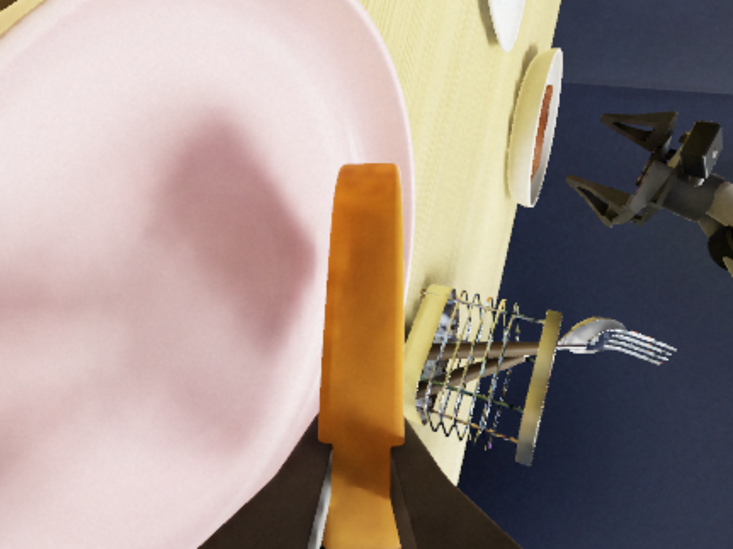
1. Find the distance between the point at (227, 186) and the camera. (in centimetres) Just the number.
15.0
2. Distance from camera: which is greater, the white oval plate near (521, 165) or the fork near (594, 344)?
white oval plate
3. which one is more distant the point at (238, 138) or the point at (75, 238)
point at (238, 138)
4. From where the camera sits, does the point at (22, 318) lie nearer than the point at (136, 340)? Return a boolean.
true
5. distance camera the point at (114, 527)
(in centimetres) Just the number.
14.2
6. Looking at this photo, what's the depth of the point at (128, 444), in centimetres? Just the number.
13.9
